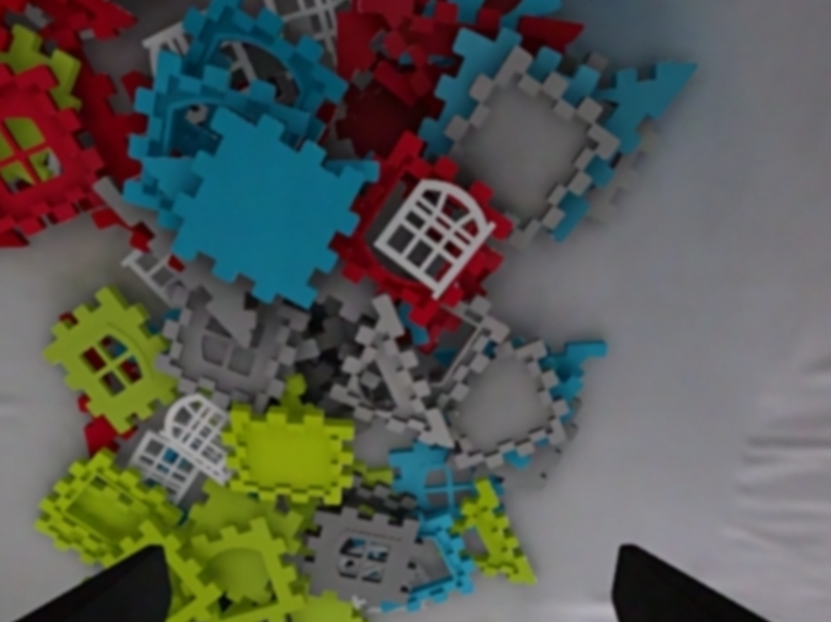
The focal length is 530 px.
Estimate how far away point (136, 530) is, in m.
0.26
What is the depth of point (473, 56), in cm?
17.3
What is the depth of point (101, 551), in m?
0.27
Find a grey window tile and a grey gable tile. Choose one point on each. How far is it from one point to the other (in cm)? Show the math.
Grey window tile: at (330, 579), depth ≈ 25.3 cm
Grey gable tile: at (404, 398), depth ≈ 21.2 cm
Offset in the image plane ≈ 9.7 cm
Depth offset = 25.3 - 21.2 = 4.1 cm
Straight-line distance = √(offset in the image plane² + depth offset²) = √(9.7² + 4.1²) = 10.5 cm
